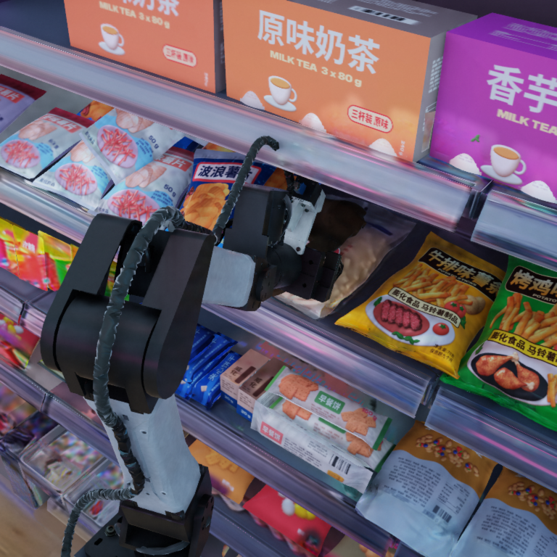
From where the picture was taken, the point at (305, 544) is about 1.321m away.
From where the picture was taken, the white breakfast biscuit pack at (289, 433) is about 1.140m away.
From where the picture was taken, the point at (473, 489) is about 1.074m away.
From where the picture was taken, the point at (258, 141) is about 0.767m away.
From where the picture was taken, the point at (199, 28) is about 0.846m away.
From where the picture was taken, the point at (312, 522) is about 1.336m away.
